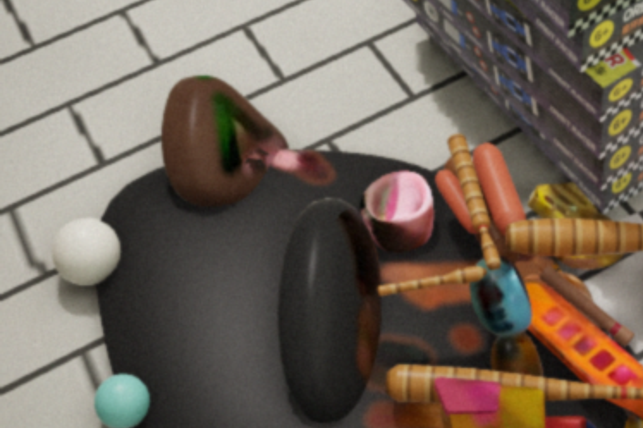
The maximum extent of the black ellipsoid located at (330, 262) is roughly 15 centimeters.
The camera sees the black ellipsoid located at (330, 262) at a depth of 92 centimeters.
